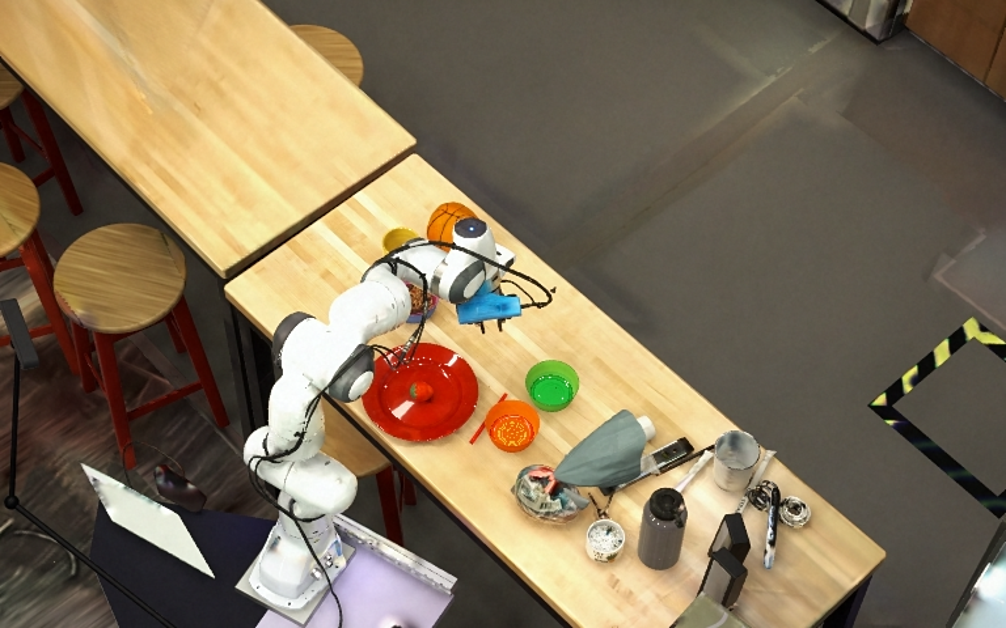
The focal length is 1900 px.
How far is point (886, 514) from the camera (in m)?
5.22
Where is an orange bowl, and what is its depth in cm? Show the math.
Pixel: (514, 433)
Opposite edges: (486, 426), (539, 426)
Size in pixels = 539 - 486 = 53 px
True size ≈ 11.7 cm
Depth = focal length × true size / size in pixels = 1900 × 11.7 / 53 = 419.4 cm
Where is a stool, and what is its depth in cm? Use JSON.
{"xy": [111, 272], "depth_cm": 480.3}
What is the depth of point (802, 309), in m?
5.60
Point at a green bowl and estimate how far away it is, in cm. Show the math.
Pixel: (557, 389)
Opposite edges: (525, 385), (578, 385)
Size in pixels = 578 - 525 = 53 px
True size ≈ 11.8 cm
Depth = focal length × true size / size in pixels = 1900 × 11.8 / 53 = 423.0 cm
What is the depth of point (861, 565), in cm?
402.1
